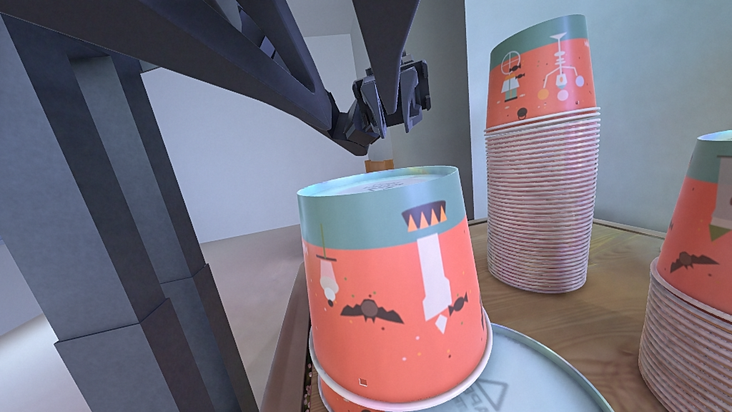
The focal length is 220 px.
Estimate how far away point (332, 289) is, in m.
0.143
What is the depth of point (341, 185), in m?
0.238
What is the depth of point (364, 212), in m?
0.125
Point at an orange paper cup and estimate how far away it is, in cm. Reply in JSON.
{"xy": [373, 315], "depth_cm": 13.4}
